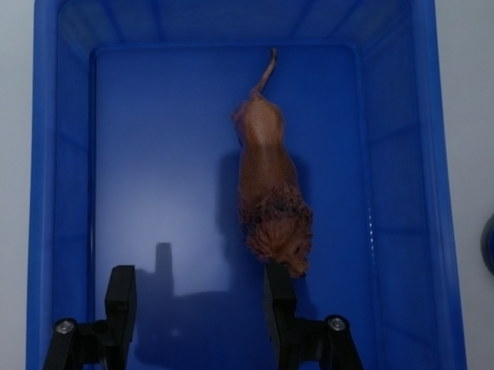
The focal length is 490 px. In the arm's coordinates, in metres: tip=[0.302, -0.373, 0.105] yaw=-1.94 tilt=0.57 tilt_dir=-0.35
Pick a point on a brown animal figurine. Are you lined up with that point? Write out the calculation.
Brown animal figurine: at (281, 216)
Going straight down, the gripper lands at: (198, 266)
Offset right in the picture ≈ 0.034 m
Offset up in the picture ≈ 0.027 m
Picture right, in the arm's axes = (cos(yaw), sin(yaw)) = (cos(-1.94), sin(-1.94)) = (-0.361, -0.933)
Picture up, in the arm's axes = (-sin(yaw), cos(yaw)) = (0.933, -0.361)
Move = offset right × picture right + offset up × picture up = 0.034 × (-0.361, -0.933) + 0.027 × (0.933, -0.361) = (0.013, -0.041) m
Goal = tip + move = (0.302, -0.373) + (0.013, -0.041) = (0.315, -0.414) m
Distance to move = √(0.013² + (-0.041)²) = 0.043 m
Lined up (within 0.02 m)? 0.043 ≥ 0.02, so no
